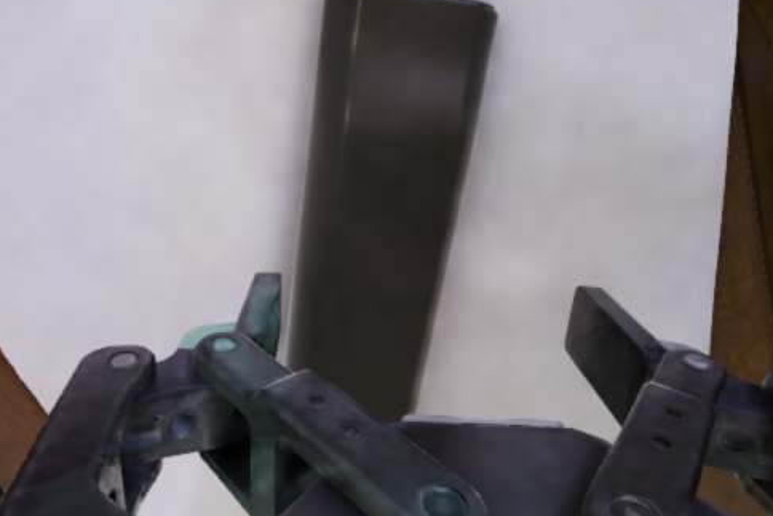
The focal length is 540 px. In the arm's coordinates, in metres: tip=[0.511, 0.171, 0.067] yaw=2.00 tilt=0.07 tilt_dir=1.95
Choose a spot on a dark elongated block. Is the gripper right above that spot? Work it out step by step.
Dark elongated block: pixel (371, 234)
Spot straight below the gripper: (414, 279)
Error right in the image ≈ -0.016 m
Error up in the image ≈ 0.016 m
Image right, in the arm's axes = (cos(yaw), sin(yaw)) = (cos(2.00), sin(2.00)) = (-0.416, 0.909)
Image up, in the arm's axes = (-sin(yaw), cos(yaw)) = (-0.909, -0.416)
Move = error right × image right + error up × image up = -0.016 × (-0.416, 0.909) + 0.016 × (-0.909, -0.416) = (-0.008, -0.021) m
New position = tip + move = (0.511, 0.171) + (-0.008, -0.021) = (0.503, 0.150) m
Length of the move = √((-0.008)² + (-0.021)²) = 0.022 m
Lined up (within 0.02 m)? 0.022 ≥ 0.02, so no
